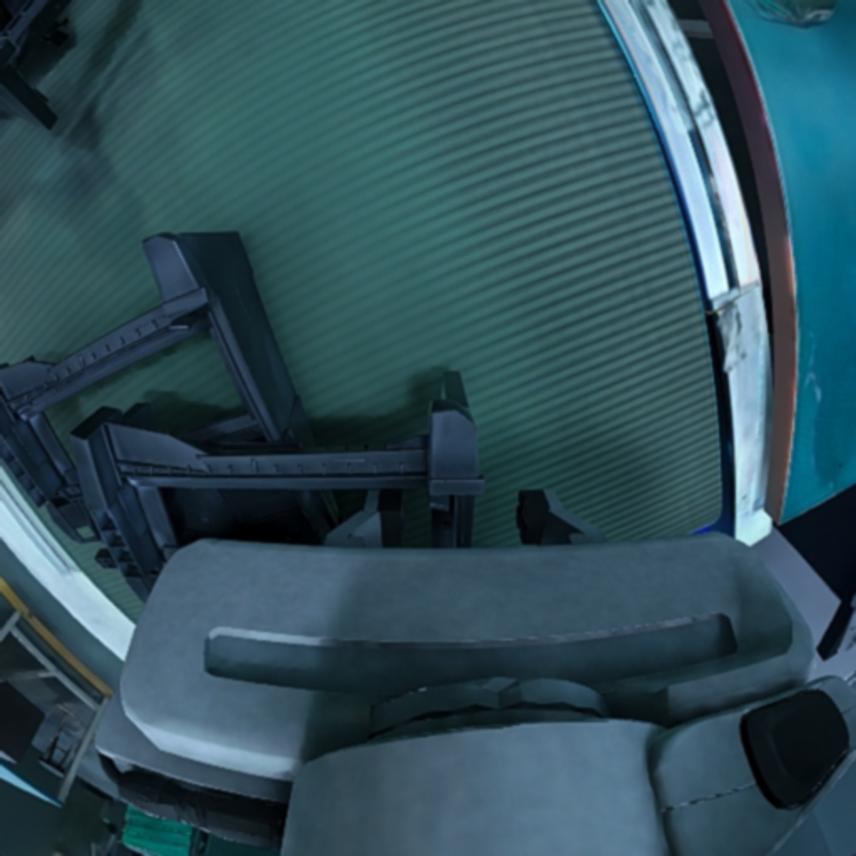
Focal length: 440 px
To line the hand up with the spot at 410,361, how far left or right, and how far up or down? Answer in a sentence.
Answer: Move 2.3cm to the left and 4.5cm up to align with the spot at 410,361.
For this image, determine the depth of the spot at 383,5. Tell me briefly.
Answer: Approximately 13.5cm.
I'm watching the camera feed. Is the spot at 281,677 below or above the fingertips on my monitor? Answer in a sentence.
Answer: In the camera image, the spot at 281,677 is below the fingertips.
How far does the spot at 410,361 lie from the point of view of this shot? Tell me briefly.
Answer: Close to 21.4cm.
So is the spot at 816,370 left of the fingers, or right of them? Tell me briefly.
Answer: From what I can see, right.
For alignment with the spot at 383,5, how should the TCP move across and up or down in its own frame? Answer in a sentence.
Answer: Aligning the claw with the spot at 383,5 in the gripper's own frame takes 3.4cm to the left and 22.4cm up.
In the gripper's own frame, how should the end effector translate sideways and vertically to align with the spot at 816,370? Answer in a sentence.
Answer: In the gripper's own frame, pointing the fingers straight at the spot at 816,370 calls for a shift of 21.6cm to the right and 5.8cm up.
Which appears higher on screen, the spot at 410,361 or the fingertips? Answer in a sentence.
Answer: The spot at 410,361 is higher in the photo.
